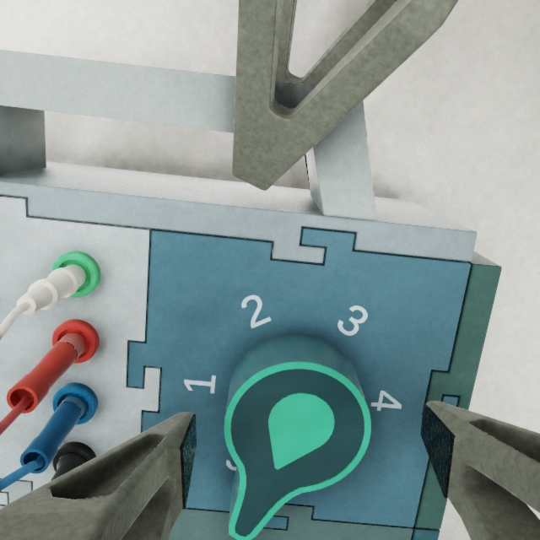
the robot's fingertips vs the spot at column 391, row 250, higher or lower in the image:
lower
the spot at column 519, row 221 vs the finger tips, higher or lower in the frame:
higher
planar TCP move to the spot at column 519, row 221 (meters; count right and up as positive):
[0.106, 0.042]
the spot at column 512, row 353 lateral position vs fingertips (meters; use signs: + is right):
0.111
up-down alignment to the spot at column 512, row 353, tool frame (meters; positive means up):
-0.025
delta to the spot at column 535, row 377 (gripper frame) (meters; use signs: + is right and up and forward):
[0.124, -0.038, 0.105]
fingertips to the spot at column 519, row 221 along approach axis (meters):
0.106
